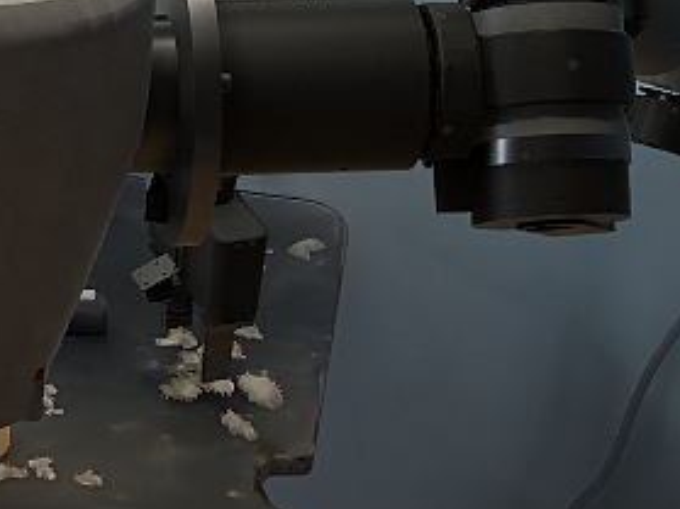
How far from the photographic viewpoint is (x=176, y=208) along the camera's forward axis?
137.1 centimetres

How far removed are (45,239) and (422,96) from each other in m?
0.23

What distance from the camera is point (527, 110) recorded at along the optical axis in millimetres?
1404

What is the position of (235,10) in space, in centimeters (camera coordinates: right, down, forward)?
(-5.9, -13.7, 137.2)

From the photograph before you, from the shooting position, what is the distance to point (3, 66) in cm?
124.0

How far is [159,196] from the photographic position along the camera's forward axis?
4.569 feet

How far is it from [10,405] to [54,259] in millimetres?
101

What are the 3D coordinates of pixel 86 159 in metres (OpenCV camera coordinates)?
(-0.134, -0.051, 1.293)

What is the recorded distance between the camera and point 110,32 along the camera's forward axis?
1263 mm

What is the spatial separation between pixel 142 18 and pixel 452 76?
19.8cm

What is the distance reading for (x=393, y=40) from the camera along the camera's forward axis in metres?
1.38

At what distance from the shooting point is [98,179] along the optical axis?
130.8cm

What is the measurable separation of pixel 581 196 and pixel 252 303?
543mm

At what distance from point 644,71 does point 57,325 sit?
0.50m

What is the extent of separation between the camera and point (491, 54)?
140.7 centimetres

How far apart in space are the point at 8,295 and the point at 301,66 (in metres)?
0.21

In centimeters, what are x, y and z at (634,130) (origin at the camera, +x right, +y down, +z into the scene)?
(21.4, -9.0, 179.9)

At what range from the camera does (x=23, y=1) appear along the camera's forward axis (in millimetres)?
1240
